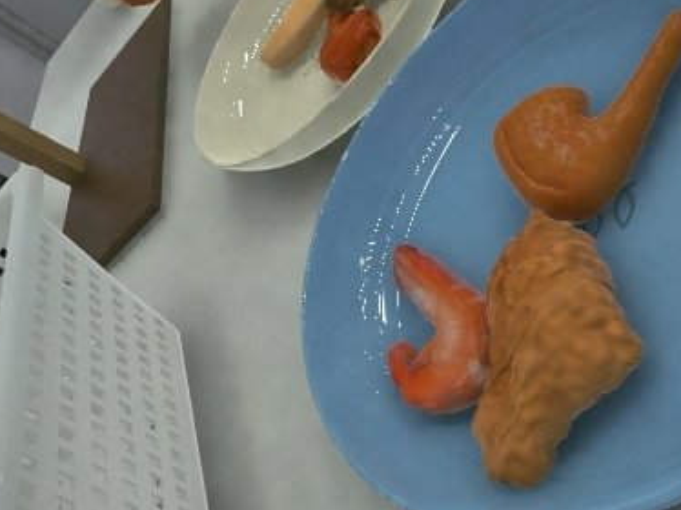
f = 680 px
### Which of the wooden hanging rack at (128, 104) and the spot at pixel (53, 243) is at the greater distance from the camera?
The wooden hanging rack at (128, 104)

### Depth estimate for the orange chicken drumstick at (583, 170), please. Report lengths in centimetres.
19.6 cm

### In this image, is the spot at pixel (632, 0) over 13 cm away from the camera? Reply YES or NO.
YES

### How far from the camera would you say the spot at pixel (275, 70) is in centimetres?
44.1 cm

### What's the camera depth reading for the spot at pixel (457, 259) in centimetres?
24.4 cm

